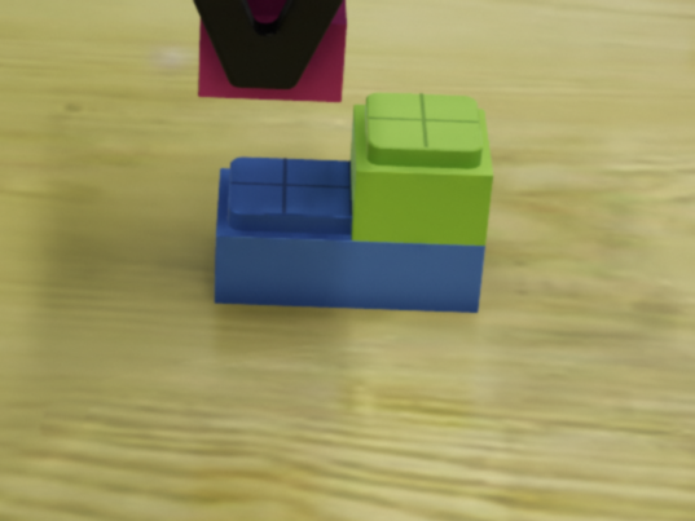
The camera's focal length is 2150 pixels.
1. What does the green square brick at (394, 177) measure across?
0.033 m
2. Estimate the distance from the camera to the green square brick at (394, 177).
0.498 m
3. How far away from the viewer does the long blue brick at (273, 255) sit?
0.511 m
